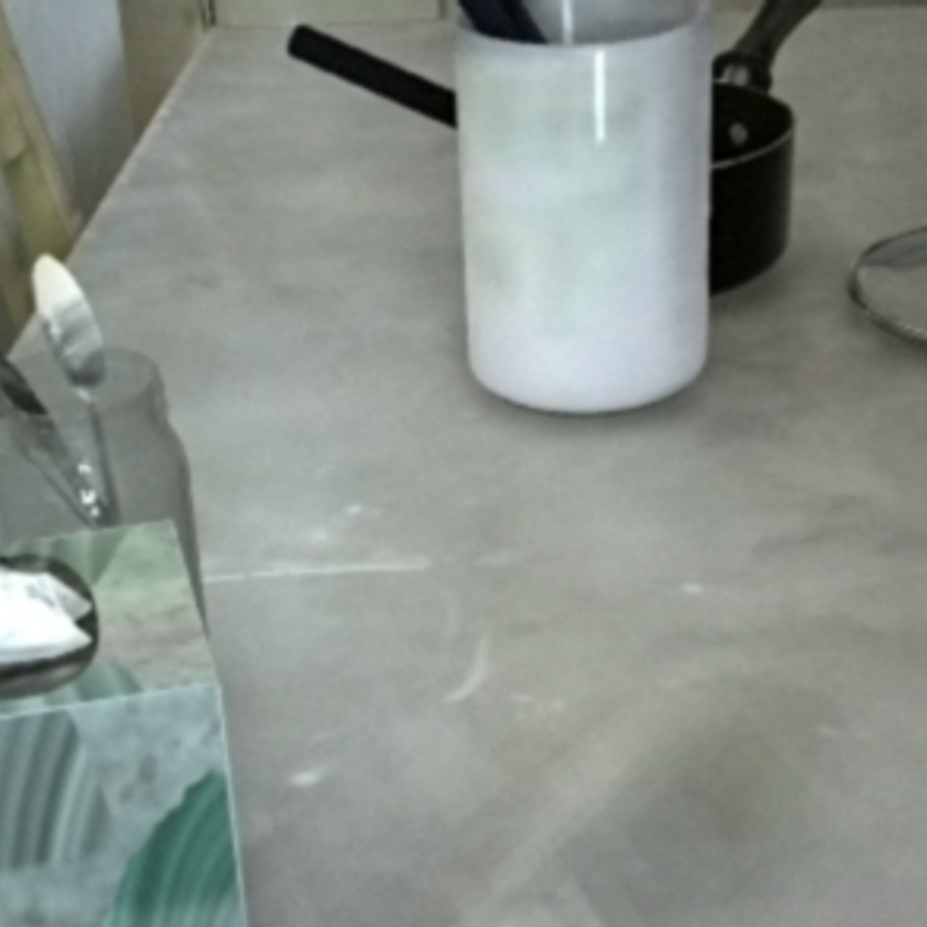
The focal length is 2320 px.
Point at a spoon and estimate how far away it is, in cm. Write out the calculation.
Position in the image: (71, 340)
Endpoints: (36, 262), (101, 392)
Span in the image = sqrt((101 - 36)^2 + (392 - 262)^2) = 145 px
Real span: about 5.4 cm
Depth = focal length * real span / span in the image = 2320 * 5.4 / 145 = 86.4 cm
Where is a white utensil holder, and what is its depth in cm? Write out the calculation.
Position in the image: (602, 112)
Endpoints: (461, 208), (707, 208)
Span in the image = 707 - 461 = 246 px
Real span: about 11.6 cm
Depth = focal length * real span / span in the image = 2320 * 11.6 / 246 = 109.4 cm
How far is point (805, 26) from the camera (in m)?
1.649
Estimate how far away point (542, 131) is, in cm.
104.7
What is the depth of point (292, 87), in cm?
160.6
